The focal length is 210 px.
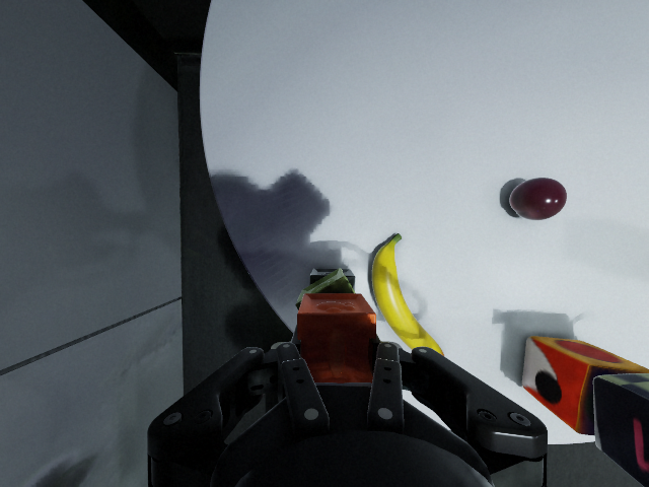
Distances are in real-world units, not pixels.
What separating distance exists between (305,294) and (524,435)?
0.483 feet

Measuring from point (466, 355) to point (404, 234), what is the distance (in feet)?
0.649

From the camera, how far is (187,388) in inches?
42.02

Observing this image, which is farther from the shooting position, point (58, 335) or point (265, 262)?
point (58, 335)

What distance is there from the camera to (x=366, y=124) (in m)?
0.302

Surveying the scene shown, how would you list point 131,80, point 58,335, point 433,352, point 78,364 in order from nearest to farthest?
point 433,352
point 58,335
point 78,364
point 131,80

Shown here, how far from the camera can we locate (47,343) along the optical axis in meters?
0.543

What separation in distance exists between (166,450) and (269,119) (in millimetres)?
339

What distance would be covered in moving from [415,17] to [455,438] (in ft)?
1.470

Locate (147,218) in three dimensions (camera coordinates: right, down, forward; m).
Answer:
(-0.699, -0.098, 0.846)

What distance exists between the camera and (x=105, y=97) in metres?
0.686

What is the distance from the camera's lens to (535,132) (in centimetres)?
30.0

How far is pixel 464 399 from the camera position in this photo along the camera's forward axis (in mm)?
92

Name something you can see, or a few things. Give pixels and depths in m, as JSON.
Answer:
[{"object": "yellow banana", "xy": [398, 322], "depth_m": 0.275}, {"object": "dark red plum", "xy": [537, 197], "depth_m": 0.260}, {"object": "toy cube block", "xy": [547, 364], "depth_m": 0.275}]

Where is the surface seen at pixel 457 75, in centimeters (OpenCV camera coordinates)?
(18.6, -23.4, 29.9)

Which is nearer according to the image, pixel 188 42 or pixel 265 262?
pixel 265 262

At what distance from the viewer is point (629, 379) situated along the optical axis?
0.698 feet

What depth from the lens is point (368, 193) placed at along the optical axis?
305 mm
